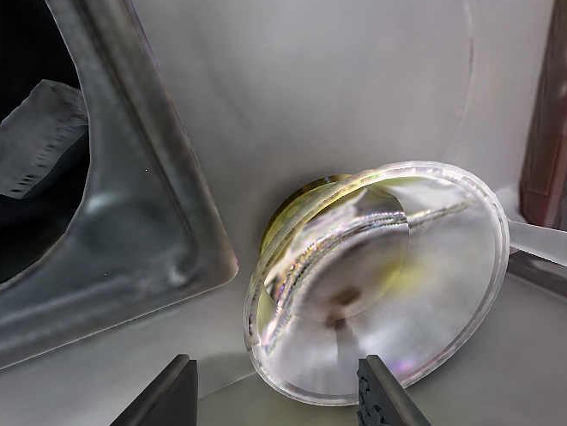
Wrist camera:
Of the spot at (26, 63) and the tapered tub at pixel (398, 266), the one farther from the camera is the spot at (26, 63).
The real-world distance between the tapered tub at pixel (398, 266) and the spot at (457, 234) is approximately 3.5 cm.
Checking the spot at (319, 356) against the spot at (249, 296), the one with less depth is the spot at (249, 296).
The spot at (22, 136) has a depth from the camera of 15.5 cm.
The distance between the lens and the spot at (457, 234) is 9.6 cm.
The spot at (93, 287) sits 10.6 cm from the camera.
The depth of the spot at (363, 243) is 11.5 cm.
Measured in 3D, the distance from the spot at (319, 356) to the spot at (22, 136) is 24.0 cm.
